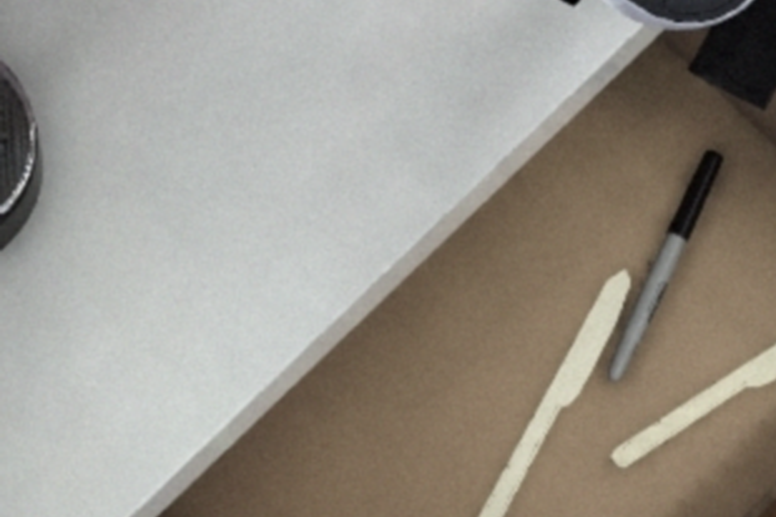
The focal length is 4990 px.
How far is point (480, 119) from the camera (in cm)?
246.9
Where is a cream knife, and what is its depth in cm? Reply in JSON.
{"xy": [764, 365], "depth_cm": 262.1}
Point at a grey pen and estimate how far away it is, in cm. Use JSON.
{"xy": [674, 244], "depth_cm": 262.6}
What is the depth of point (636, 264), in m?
2.635
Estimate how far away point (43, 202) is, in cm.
244.6
